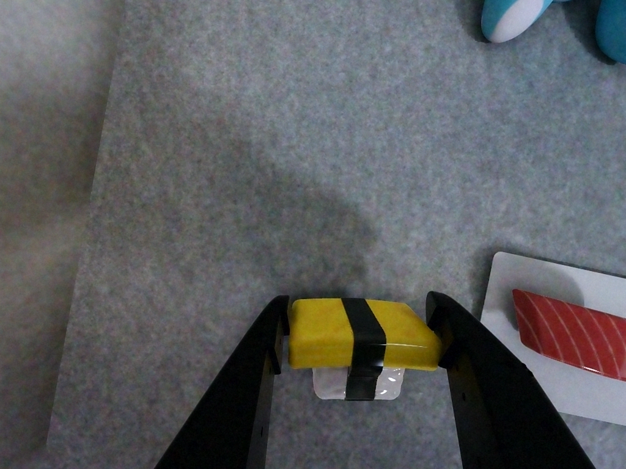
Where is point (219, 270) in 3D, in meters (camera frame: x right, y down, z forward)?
(-0.041, 0.016, 0.086)

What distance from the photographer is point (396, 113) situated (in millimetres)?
86

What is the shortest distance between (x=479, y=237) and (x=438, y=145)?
45 mm

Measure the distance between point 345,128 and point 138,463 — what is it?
172 mm

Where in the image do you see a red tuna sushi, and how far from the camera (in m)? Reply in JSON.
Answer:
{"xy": [571, 334], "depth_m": 0.066}

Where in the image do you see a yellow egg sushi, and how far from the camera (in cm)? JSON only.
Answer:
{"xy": [334, 335], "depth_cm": 5.1}

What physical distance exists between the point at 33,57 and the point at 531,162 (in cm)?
20.4

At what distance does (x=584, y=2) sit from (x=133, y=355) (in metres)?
0.252

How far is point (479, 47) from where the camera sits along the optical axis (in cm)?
8.7

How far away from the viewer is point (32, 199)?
0.260ft

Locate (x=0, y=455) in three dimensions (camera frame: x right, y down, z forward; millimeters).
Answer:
(-132, 93, 83)

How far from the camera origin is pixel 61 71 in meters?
0.081

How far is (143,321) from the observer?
0.085 meters

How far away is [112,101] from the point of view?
86 millimetres

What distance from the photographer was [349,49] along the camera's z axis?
0.086 m

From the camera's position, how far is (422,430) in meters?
0.086
